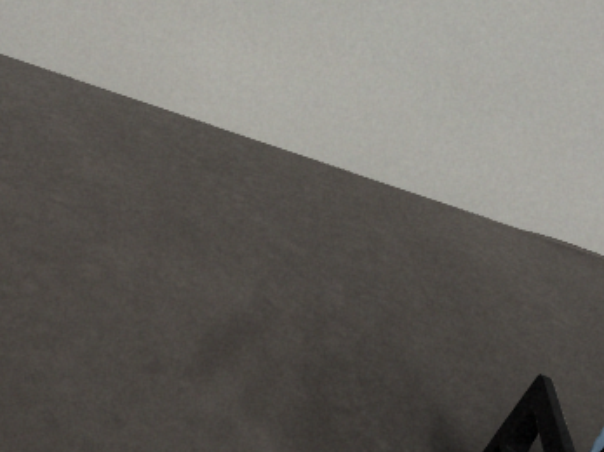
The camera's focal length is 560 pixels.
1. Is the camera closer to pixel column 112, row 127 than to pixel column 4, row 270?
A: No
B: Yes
A
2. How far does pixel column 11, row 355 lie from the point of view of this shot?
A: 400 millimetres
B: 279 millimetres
B
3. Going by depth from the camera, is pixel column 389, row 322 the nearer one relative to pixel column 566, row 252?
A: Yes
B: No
A
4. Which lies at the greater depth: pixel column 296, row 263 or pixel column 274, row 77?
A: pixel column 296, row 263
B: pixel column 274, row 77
B
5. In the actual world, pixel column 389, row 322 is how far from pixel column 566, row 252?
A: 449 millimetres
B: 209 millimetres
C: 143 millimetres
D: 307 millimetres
A
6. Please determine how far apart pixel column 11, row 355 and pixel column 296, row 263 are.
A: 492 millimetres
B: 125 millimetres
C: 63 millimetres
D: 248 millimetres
D
